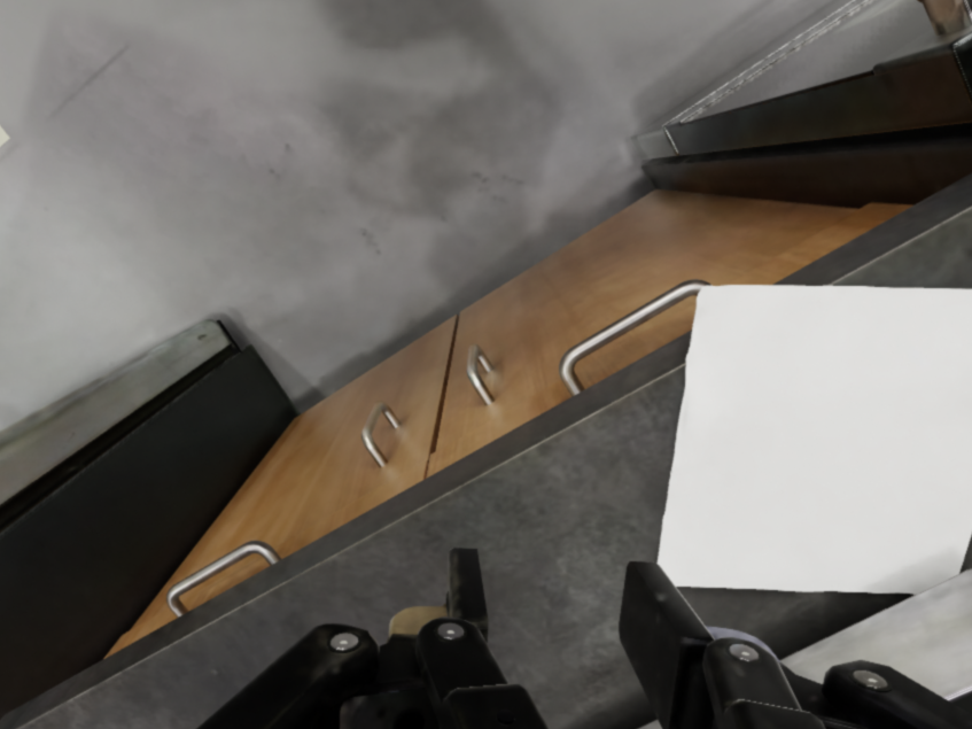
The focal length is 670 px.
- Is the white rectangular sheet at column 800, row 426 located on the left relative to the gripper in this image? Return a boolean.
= false
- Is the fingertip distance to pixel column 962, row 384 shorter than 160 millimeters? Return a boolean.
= false
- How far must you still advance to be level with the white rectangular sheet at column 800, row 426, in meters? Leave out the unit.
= 0.167
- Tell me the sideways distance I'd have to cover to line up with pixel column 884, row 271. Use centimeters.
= 16.9 to the right
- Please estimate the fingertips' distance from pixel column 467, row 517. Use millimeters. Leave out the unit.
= 195
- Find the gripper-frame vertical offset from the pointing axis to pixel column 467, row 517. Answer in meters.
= 0.051 down
